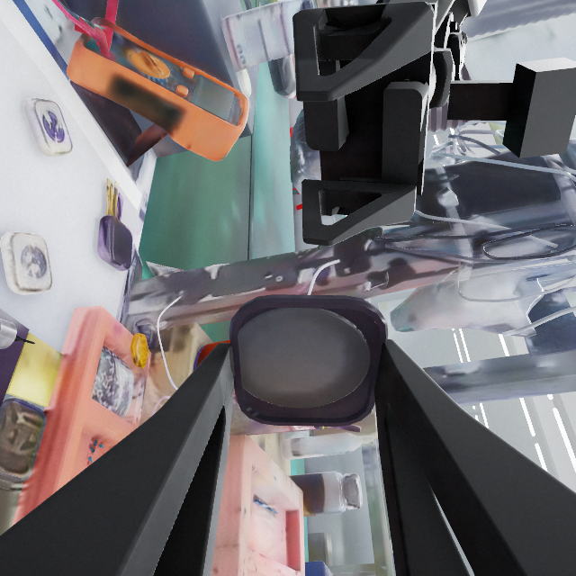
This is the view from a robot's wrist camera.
**How far is the white case located at (17, 251) from where the picture was taken?
A. 0.217 meters
B. 0.143 meters
C. 0.094 meters
D. 0.329 meters**
D

**How far is the orange multimeter located at (168, 94) from where the picture was taken?
A. 1.236 meters
B. 0.626 meters
C. 0.880 meters
D. 0.446 meters**
D

**How far is the dark grey cover located at (292, 375) from where the picture was taken?
A. 0.309 meters
B. 0.511 meters
C. 0.113 meters
D. 0.186 meters**
C

**How far is point (101, 339) from where the picture was taken?
A. 1.686 meters
B. 0.379 meters
C. 3.555 meters
D. 0.800 meters**
B

**How far is the grey electric screwdriver located at (5, 333) from where the picture was taken?
A. 0.285 meters
B. 0.109 meters
C. 0.176 meters
D. 0.460 meters**
A

